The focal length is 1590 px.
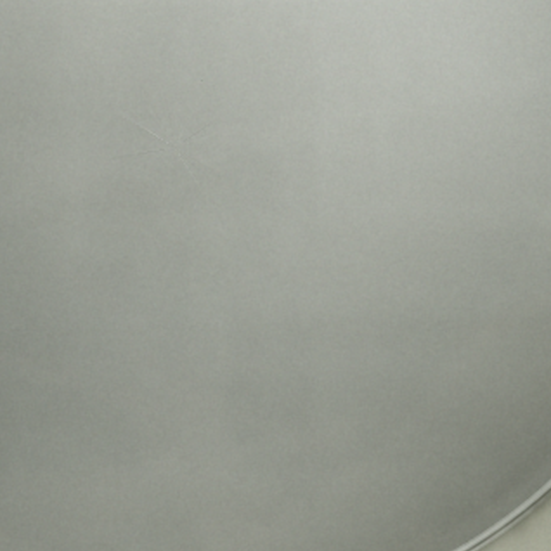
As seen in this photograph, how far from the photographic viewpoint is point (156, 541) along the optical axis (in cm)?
8.2

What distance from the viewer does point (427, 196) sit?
0.076 meters

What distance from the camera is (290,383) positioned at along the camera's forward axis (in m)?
0.079

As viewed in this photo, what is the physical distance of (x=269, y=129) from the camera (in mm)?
74

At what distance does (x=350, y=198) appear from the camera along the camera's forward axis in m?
0.075

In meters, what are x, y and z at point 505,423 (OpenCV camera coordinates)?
(0.011, 0.007, 0.080)

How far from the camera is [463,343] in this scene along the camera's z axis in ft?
0.257

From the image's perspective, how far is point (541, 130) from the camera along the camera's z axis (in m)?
0.075

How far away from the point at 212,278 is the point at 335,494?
13 mm

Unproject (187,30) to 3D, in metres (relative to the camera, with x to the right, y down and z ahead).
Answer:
(-0.004, -0.011, 0.072)

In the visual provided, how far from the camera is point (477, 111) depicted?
2.92 inches

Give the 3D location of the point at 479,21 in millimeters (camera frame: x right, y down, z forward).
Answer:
(9, -12, 72)

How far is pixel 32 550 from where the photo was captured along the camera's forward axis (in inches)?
3.21
